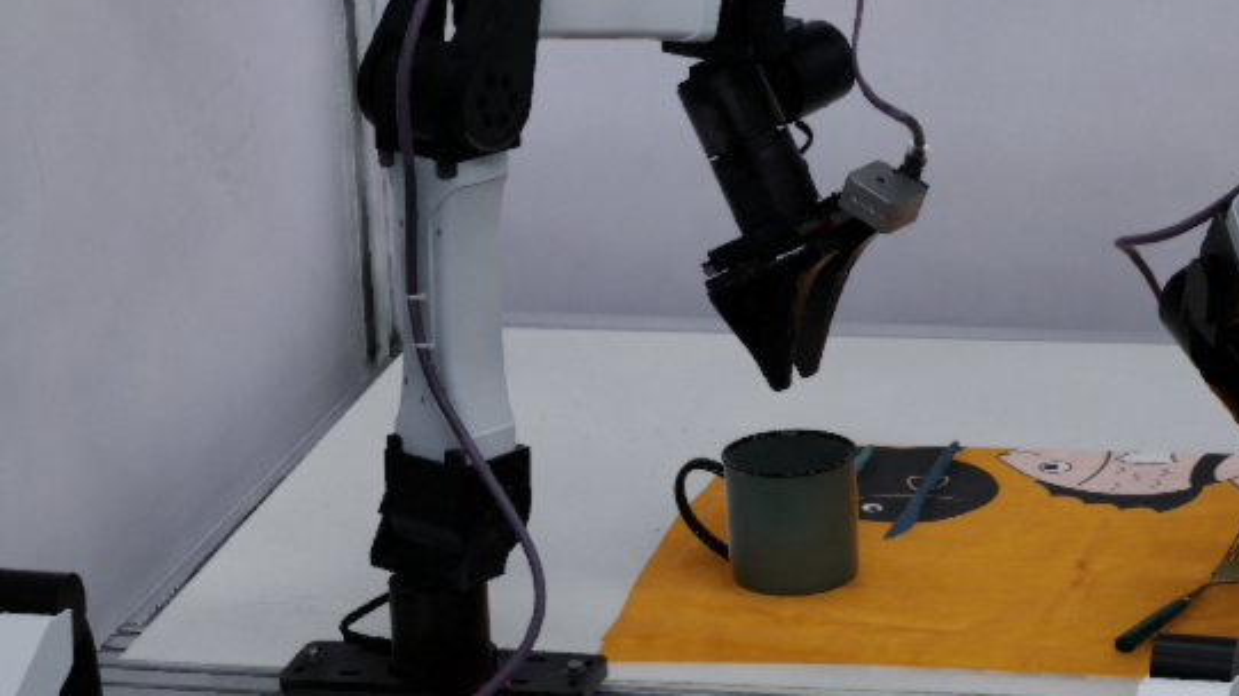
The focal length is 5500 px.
Input: What's the distance from my viewpoint to the dark green mug near (818, 541), in m? Round it. Just the number.
Output: 3.6
Input: Could you estimate how far the fork near (1226, 568) is from the camera, in m? Round it. Just the number.
Output: 3.6
Input: Does the width of the dark green mug near (818, 541) exceed 0.29 m? Answer yes or no.
Output: No.
